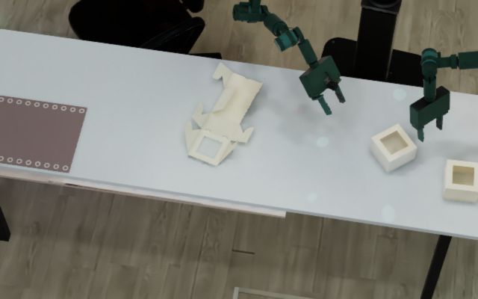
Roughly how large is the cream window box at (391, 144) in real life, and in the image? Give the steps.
Physical span ≈ 14.3 cm
Endpoints: (383, 130), (402, 165)
Span in the image = sqrt((402 - 383)^2 + (165 - 130)^2) = 40 px
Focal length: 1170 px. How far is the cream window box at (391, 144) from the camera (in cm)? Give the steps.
Distance = focal length * physical span / span in the image = 1170 * 14.3 / 40 = 418.3 cm
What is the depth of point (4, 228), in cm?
499.6
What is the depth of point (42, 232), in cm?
511.3
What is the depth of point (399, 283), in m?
4.97
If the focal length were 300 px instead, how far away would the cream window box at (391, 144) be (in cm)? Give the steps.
Distance = focal length * physical span / span in the image = 300 * 14.3 / 40 = 107.2 cm
